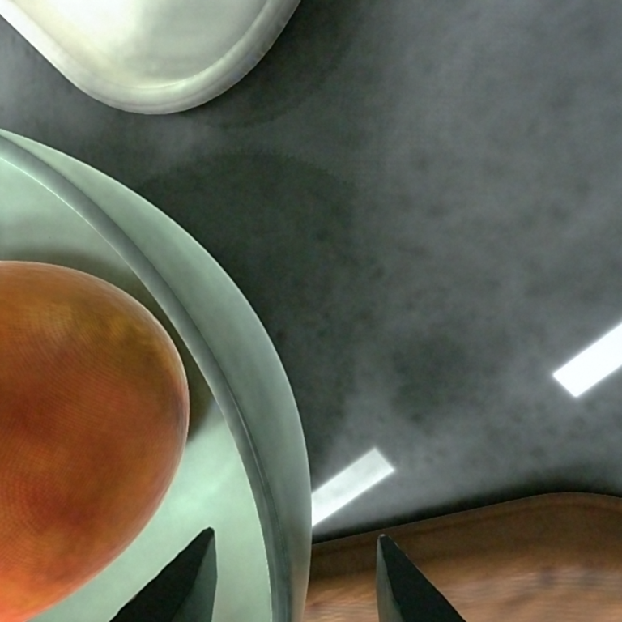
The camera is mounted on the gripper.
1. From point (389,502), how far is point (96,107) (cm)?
12.4
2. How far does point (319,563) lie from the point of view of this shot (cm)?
12.5
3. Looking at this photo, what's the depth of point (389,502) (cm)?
12.3
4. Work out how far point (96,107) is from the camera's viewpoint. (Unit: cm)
12.9
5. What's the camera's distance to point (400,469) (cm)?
12.0
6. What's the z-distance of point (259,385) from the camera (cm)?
7.0
